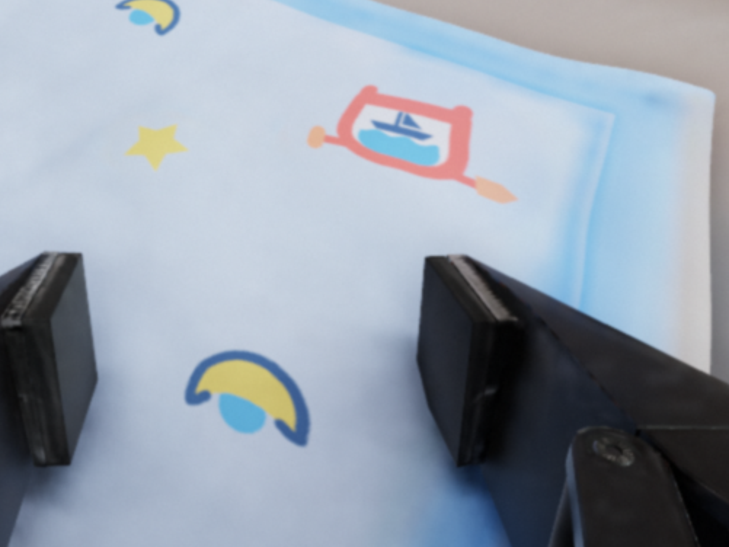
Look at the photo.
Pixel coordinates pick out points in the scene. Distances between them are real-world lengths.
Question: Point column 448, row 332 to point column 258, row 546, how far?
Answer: 44mm

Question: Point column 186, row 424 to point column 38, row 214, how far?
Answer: 57mm

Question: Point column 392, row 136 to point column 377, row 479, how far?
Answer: 75mm

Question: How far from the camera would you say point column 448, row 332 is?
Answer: 90mm

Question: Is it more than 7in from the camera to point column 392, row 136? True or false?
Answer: false

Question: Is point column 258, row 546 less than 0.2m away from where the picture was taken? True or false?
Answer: true

